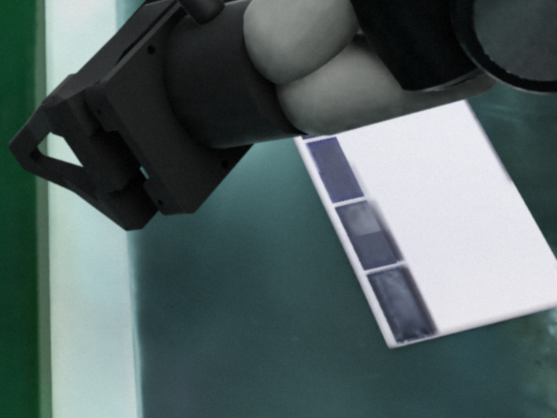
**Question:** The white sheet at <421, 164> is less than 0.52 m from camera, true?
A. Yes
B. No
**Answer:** B.

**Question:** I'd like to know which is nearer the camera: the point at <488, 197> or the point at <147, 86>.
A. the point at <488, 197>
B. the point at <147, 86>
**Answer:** B.

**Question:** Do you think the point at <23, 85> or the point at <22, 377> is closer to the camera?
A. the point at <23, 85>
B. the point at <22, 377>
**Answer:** B.

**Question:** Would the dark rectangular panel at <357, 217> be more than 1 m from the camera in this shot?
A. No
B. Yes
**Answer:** A.

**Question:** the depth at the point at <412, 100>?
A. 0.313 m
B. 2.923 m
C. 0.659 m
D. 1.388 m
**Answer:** C.

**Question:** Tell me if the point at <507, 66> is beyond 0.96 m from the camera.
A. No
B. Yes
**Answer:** A.

